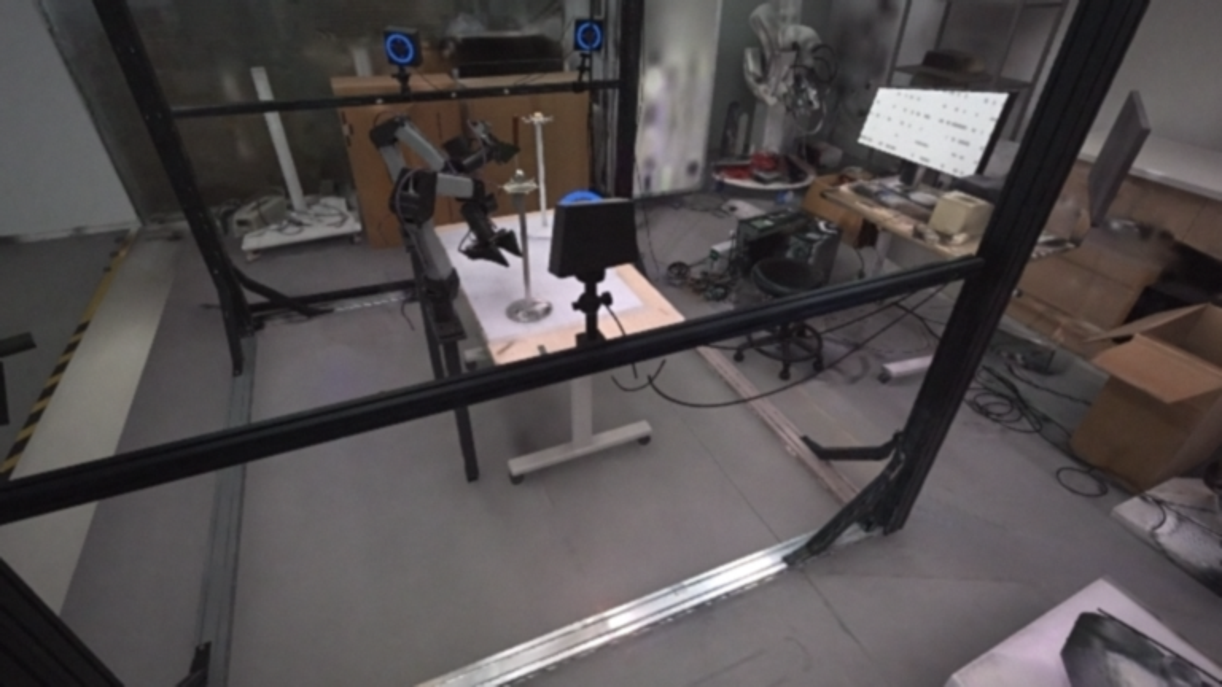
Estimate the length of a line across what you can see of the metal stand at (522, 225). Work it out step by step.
True size ≈ 44.3 cm
Edge pixels: (518, 170), (531, 322)
Apparent size = sqrt((531 - 518)^2 + (322 - 170)^2) = 153 px
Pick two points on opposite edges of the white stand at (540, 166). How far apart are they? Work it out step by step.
True size ≈ 44.6 cm
Edge pixels: (540, 113), (540, 240)
Apparent size = 240 - 113 = 127 px
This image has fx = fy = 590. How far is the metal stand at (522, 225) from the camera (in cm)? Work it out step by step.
Depth = focal length * true size / apparent size = 590 * 44.3 / 153 = 170.8 cm
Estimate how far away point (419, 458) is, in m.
2.172
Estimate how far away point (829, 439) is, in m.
2.274
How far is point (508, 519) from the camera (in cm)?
195.3
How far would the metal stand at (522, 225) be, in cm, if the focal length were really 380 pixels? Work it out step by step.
Depth = focal length * true size / apparent size = 380 * 44.3 / 153 = 110.0 cm
